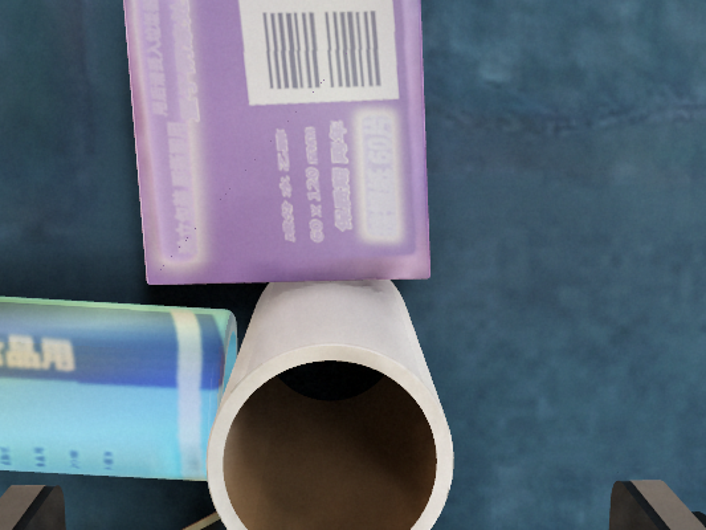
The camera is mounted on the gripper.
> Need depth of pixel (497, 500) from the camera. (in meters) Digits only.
0.276
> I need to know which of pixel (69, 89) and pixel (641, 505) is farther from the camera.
pixel (69, 89)
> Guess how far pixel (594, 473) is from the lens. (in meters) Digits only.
0.275
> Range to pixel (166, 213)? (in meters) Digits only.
0.214
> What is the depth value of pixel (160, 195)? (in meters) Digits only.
0.213
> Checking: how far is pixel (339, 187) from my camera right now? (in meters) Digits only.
0.213
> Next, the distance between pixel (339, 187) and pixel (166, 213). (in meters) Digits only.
0.041
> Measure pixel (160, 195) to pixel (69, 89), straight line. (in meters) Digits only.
0.060
